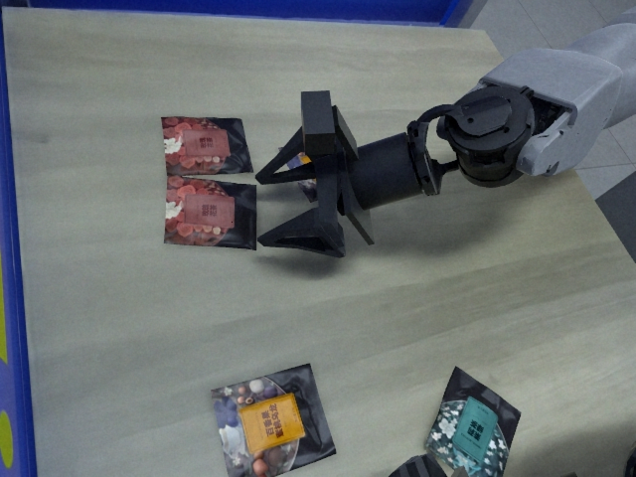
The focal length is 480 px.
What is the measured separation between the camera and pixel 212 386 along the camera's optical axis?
0.41 metres

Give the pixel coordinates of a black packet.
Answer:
(196,220)

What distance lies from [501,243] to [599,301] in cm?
14.3

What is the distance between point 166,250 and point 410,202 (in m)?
0.29

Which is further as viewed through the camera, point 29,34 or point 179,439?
point 29,34

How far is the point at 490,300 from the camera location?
0.55 m

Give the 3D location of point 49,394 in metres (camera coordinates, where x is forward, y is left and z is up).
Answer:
(0.375, 0.209, -0.121)

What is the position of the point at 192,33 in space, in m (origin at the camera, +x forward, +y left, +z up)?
(0.618, 0.161, 0.263)

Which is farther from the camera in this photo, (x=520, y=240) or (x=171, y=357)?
(x=520, y=240)

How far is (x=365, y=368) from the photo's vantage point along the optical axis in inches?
18.27

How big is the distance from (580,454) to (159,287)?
0.45 m

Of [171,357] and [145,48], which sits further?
[145,48]

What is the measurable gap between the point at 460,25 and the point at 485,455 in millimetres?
722

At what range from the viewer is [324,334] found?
0.47 m

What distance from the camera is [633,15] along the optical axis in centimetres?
59.6

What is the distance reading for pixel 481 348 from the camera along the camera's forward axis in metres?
0.52

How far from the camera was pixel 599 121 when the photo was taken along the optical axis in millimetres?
444

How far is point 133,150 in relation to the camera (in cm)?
50.6
